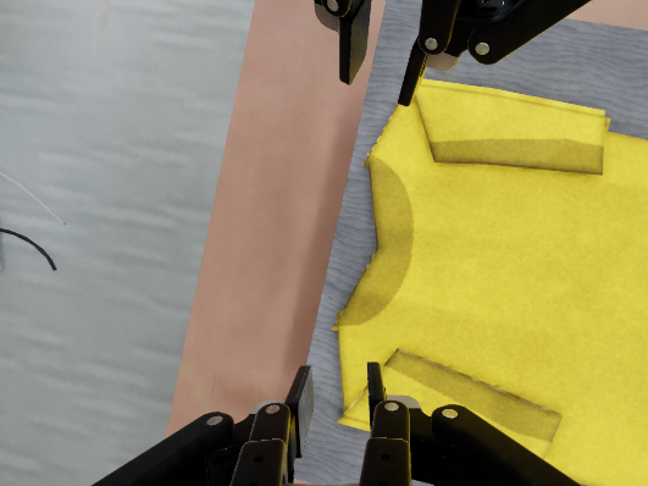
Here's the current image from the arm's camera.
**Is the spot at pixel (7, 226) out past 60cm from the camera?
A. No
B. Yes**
B.

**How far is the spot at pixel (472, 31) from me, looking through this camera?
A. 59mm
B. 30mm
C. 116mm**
C.

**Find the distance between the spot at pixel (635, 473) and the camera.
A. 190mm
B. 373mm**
A.

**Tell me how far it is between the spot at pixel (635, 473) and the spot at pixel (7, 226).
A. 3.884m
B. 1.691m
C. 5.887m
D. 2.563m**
B.

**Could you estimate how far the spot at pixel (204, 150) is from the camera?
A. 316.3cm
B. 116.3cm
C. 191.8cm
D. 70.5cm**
B.

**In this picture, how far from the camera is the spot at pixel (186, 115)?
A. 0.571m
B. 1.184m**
B.

